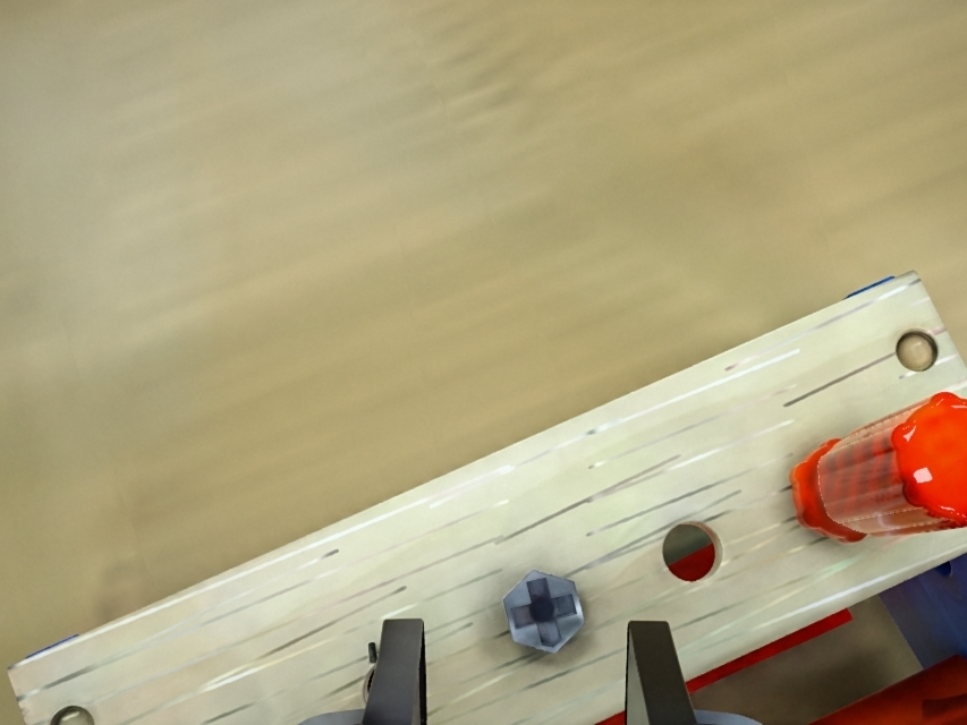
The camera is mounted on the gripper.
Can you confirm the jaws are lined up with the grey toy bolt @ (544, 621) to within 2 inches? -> Yes
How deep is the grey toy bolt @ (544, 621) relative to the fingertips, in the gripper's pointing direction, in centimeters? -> 7.4 centimeters more.
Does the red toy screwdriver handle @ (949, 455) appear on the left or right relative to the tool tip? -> The red toy screwdriver handle @ (949, 455)? right.
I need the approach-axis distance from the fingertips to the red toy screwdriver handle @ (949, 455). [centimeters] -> I'd say 1.6 centimeters.
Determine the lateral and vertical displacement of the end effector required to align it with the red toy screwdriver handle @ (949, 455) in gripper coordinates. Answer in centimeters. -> To line the gripper up with the red toy screwdriver handle @ (949, 455) in its own frame, it should move 7.8 centimeters right and 3.5 centimeters up.
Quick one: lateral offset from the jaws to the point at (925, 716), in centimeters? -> It's 11.6 centimeters right.
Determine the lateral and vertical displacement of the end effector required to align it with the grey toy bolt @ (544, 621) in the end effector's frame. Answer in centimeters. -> Move the gripper 0.7 centimeters right and 2.5 centimeters down.
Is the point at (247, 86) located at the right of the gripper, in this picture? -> No
